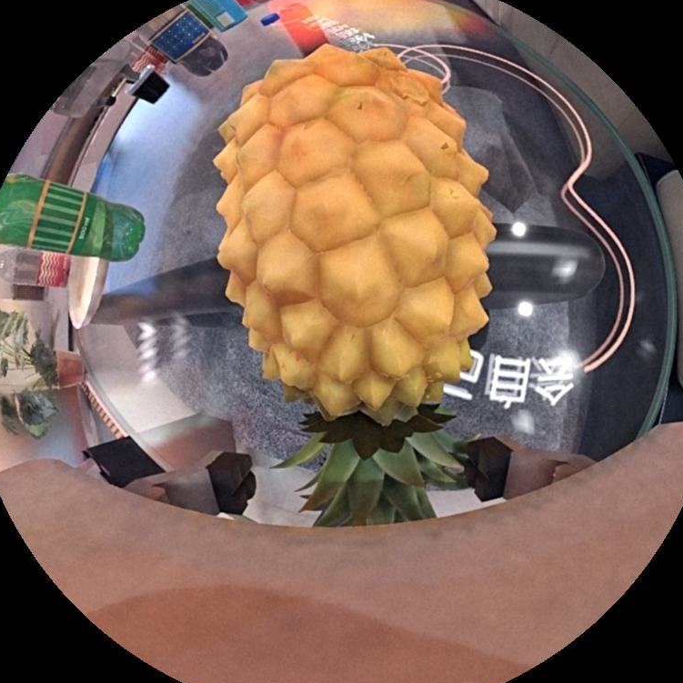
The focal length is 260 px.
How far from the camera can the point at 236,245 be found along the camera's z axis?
6.1 centimetres

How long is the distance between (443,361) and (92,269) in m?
0.474

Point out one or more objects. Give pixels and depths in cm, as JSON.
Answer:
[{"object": "potted plant", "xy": [66, 363], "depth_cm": 93.9}, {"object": "cream plate", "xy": [88, 297], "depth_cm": 26.3}, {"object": "green soda bottle", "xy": [74, 230], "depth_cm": 12.4}, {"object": "pineapple", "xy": [356, 134], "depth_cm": 4.5}]

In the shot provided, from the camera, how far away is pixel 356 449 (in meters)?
0.081

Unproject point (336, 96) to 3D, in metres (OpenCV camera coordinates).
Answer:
(-0.002, -0.060, 0.044)

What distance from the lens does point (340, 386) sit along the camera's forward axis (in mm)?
68

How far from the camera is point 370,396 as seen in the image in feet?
0.209

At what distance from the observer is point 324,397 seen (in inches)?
2.69

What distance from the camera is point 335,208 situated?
4.5 centimetres

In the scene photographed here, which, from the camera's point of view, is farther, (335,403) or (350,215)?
(335,403)

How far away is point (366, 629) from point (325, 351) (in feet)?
0.185

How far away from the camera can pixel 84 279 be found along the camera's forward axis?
0.903ft

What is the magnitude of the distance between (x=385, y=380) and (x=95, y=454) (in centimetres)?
61.2

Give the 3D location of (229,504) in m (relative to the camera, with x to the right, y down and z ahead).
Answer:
(-0.036, 0.053, 0.067)

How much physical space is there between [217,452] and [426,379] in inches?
2.95

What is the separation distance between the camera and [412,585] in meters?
0.020

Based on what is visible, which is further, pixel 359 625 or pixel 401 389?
pixel 401 389

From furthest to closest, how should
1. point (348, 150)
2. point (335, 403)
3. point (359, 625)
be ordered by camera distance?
point (335, 403) > point (348, 150) > point (359, 625)
